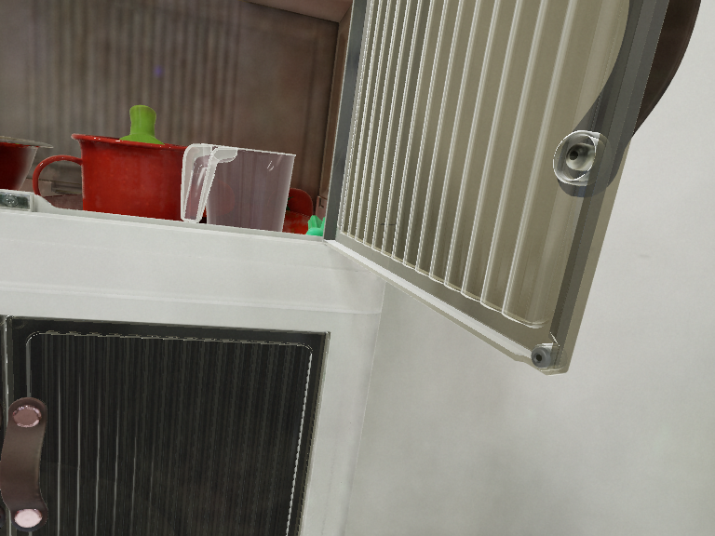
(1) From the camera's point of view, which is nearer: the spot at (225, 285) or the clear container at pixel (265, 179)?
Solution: the spot at (225, 285)
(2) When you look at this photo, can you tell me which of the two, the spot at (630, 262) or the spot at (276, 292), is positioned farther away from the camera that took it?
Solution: the spot at (630, 262)
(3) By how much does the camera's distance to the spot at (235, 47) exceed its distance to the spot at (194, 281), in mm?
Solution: approx. 235 mm
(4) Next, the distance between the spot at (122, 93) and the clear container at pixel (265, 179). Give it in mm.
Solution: approx. 258 mm
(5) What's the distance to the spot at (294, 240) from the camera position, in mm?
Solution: approx. 292 mm
